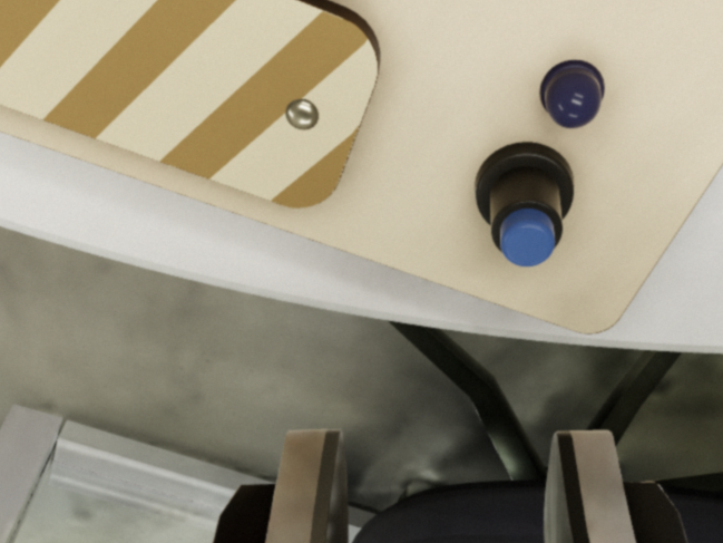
Query: Please say distance from gripper finger tip until pixel (x=28, y=127). Measure in cm.
Result: 9.0
Query: Please say distance from gripper finger tip until pixel (x=397, y=51). Measure in cm.
Result: 6.5
